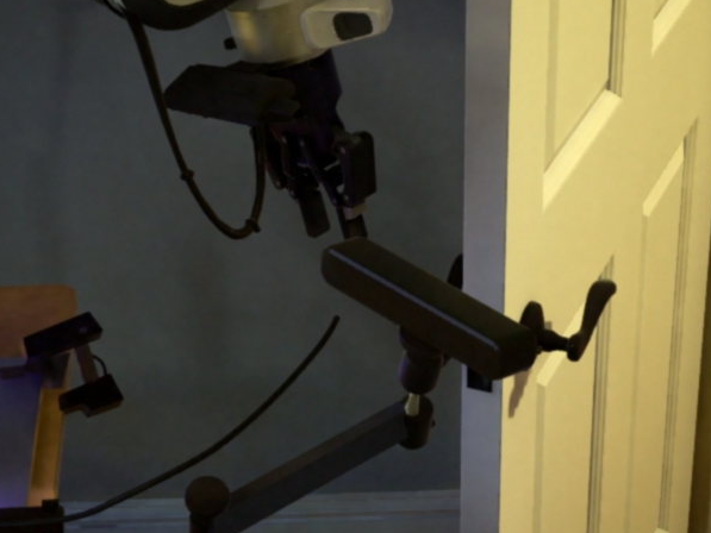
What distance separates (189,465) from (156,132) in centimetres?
143.0

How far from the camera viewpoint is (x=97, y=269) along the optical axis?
110.46 inches

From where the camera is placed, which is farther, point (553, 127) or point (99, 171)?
point (99, 171)

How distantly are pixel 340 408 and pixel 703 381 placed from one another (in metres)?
0.495

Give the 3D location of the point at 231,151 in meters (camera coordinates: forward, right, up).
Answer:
(2.721, -0.157, 0.146)

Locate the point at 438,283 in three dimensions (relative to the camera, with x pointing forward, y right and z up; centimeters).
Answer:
(138.1, 5.4, -1.1)

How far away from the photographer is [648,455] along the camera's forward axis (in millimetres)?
2577

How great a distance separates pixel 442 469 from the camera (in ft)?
9.819

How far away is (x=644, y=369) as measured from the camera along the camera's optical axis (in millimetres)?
2467

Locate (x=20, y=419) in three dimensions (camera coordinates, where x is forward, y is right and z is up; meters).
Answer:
(1.944, -0.303, -0.138)

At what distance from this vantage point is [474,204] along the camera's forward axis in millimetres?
1825

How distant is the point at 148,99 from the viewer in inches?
105.46

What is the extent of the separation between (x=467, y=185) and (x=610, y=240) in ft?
1.314

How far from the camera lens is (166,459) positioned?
297.0cm

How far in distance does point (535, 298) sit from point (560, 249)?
2.82 inches

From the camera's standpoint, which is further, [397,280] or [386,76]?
[386,76]

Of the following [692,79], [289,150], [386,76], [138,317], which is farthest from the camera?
[138,317]

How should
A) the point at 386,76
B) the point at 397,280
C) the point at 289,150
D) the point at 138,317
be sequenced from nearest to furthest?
the point at 397,280 → the point at 289,150 → the point at 386,76 → the point at 138,317

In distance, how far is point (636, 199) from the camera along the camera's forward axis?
7.391 ft

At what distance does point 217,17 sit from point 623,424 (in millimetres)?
707

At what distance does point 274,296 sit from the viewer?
9.305 ft

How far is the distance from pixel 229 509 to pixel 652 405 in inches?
49.84

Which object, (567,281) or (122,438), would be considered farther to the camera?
(122,438)
